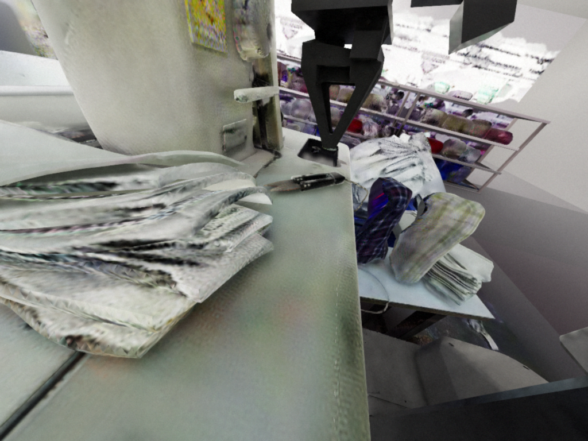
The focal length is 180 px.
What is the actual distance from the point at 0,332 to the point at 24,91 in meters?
0.394

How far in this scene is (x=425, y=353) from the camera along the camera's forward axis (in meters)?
0.484

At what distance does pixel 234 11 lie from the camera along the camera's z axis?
0.147m

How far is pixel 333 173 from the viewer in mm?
226

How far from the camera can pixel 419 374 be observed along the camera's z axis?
0.483 metres

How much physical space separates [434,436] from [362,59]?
476 millimetres

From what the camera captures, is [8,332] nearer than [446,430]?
Yes

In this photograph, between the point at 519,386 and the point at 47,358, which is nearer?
the point at 47,358

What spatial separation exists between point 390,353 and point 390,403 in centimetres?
11.1

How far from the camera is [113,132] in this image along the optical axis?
14.0 centimetres

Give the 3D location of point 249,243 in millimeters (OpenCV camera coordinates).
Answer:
(-23, 12, 94)

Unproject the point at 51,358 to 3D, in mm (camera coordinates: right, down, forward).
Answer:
(-86, 49, 64)

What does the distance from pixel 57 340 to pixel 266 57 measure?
0.940ft

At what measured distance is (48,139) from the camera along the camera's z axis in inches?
4.47

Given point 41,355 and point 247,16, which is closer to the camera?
point 41,355

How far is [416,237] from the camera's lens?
1.363ft

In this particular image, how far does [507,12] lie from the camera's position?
0.355 feet
